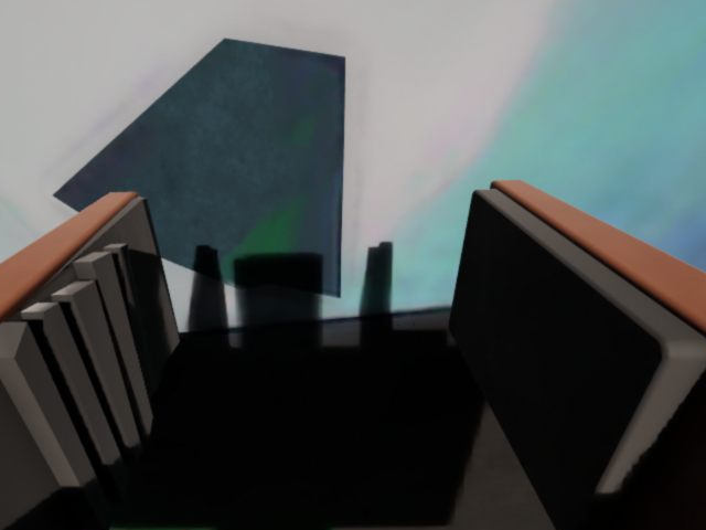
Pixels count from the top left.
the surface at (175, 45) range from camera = 0.099 m
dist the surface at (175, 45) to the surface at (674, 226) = 0.161 m
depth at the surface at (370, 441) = 0.175 m
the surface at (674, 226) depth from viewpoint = 0.147 m
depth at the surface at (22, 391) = 0.027 m
